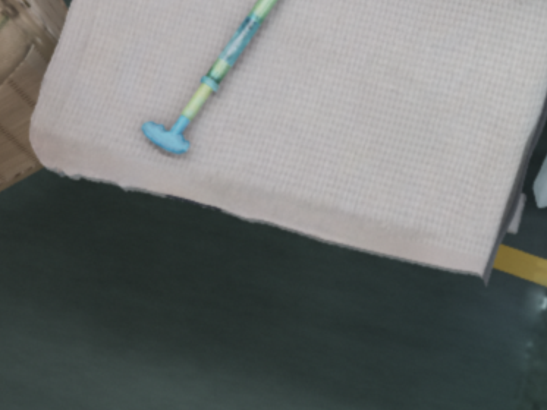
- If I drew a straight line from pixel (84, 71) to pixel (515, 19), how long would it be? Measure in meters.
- 0.66 m
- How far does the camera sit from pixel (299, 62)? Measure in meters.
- 3.89 m
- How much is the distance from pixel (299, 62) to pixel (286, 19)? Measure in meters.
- 0.07 m
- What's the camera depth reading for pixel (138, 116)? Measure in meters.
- 3.91 m
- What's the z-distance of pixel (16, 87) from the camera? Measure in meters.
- 4.13 m
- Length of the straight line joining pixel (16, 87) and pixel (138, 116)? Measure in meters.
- 0.30 m
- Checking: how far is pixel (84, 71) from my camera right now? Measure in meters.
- 3.94 m
